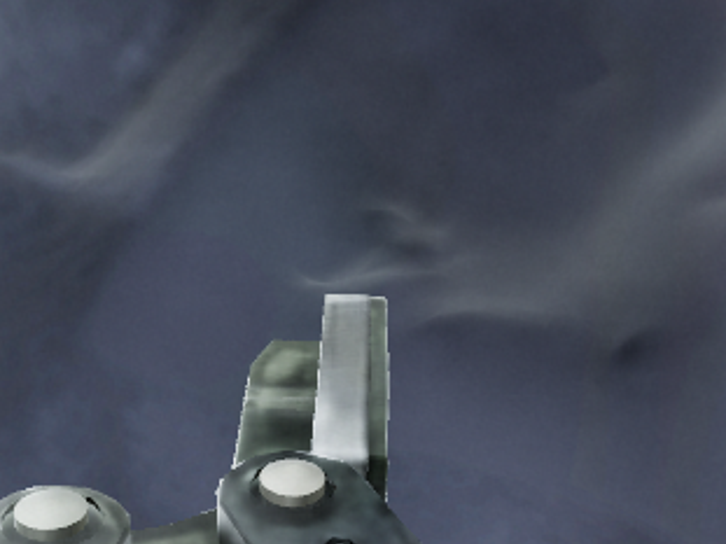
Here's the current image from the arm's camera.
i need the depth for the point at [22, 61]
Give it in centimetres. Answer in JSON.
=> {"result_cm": 19.4}
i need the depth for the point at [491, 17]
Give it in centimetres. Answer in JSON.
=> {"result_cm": 19.1}
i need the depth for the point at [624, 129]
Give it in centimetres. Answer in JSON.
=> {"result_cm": 20.1}
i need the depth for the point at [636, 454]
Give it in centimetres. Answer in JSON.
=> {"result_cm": 26.4}
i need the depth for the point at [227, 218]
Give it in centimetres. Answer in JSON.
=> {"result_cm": 22.4}
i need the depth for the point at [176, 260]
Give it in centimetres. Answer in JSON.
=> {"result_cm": 23.1}
